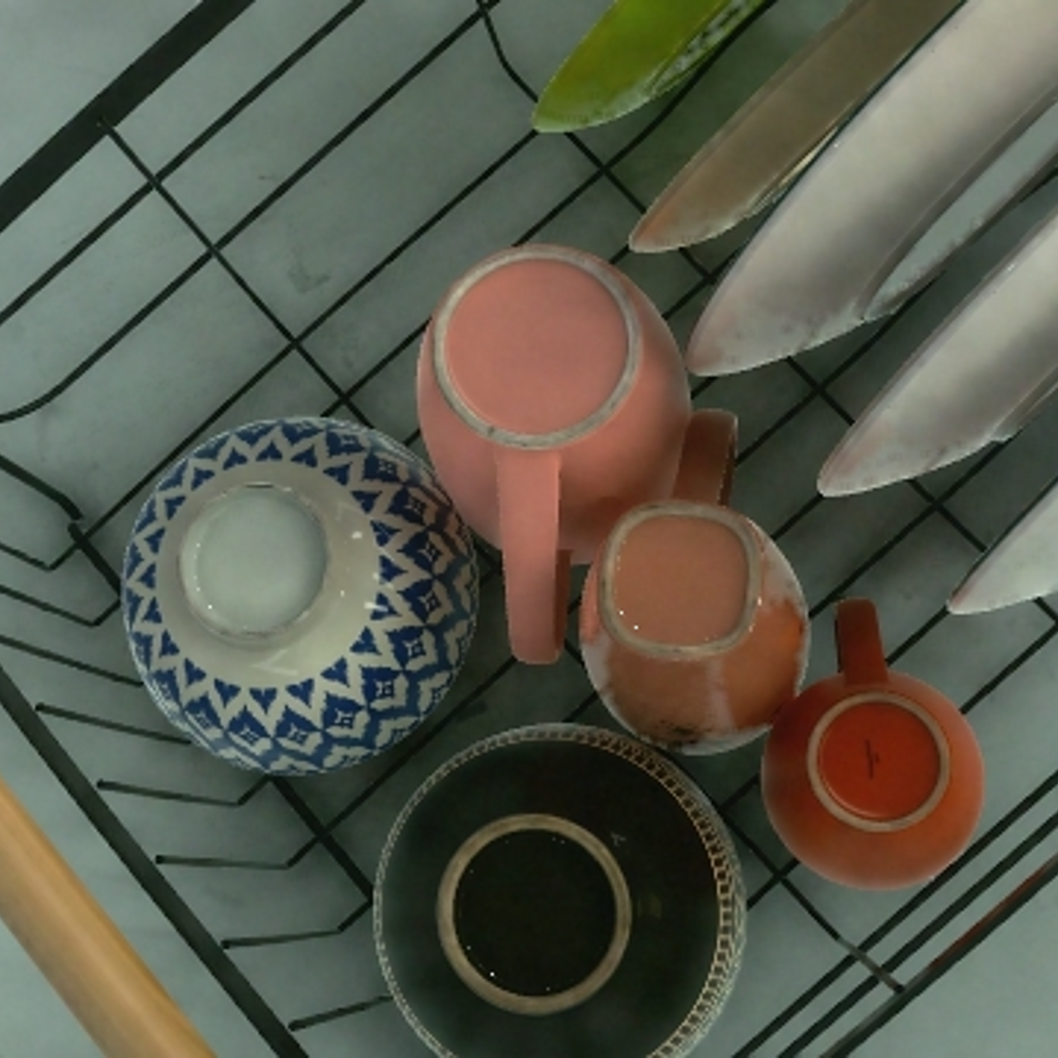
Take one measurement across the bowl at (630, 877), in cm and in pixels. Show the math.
True size ≈ 10.8 cm
Opposite edges: (376, 890), (746, 890)
Size in the image = 746 - 376 = 370 px
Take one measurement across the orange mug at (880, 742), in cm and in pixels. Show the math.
True size ≈ 6.3 cm
Opposite edges: (773, 828), (943, 694)
Size in the image = sqrt((943 - 773)^2 + (828 - 694)^2) = 216 px
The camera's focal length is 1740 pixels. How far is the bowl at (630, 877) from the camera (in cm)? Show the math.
Distance = focal length * true size / size in the image = 1740 * 10.8 / 370 = 50.8 cm
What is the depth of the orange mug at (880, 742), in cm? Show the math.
Distance = focal length * true size / size in the image = 1740 * 6.3 / 216 = 50.8 cm
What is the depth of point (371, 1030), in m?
0.56
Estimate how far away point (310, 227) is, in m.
0.62
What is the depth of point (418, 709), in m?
0.55
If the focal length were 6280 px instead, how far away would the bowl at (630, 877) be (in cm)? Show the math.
Distance = focal length * true size / size in the image = 6280 * 10.8 / 370 = 183.3 cm
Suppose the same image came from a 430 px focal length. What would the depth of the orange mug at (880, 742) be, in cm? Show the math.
Distance = focal length * true size / size in the image = 430 * 6.3 / 216 = 12.5 cm
